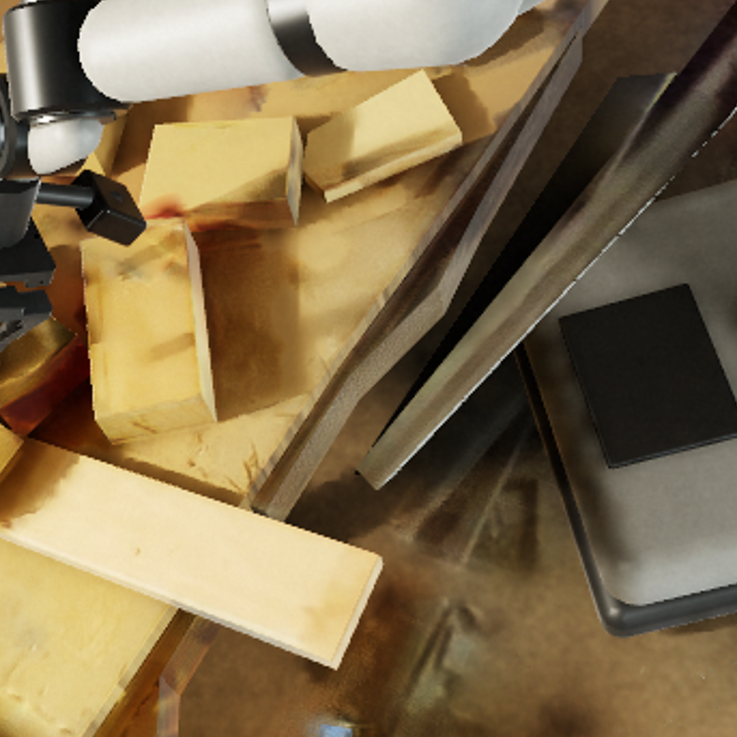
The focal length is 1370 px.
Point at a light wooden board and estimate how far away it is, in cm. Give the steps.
Pixel: (99, 506)
Opposite edges: (152, 596), (193, 492)
Size in pixels = √((193 − 152)² + (596 − 492)²) = 112 px
Real size ≈ 7.6 cm
Depth = focal length × real size ÷ size in pixels = 1370 × 7.6 ÷ 112 = 93.0 cm
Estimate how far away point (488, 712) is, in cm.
160.2
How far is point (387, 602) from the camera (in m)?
1.693
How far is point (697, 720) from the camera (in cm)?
153.6
